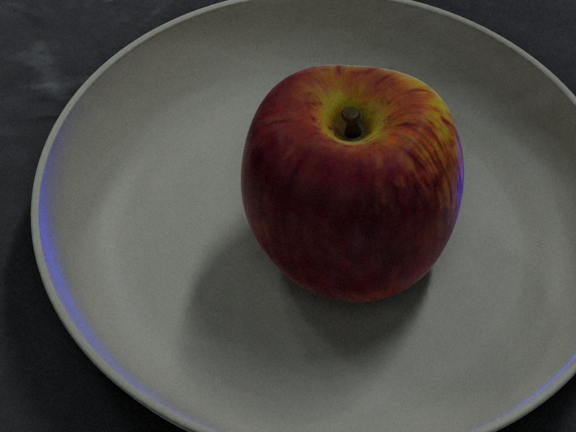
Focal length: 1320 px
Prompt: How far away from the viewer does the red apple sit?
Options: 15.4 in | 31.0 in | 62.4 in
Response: 15.4 in

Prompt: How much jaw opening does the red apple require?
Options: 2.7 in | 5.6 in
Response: 2.7 in

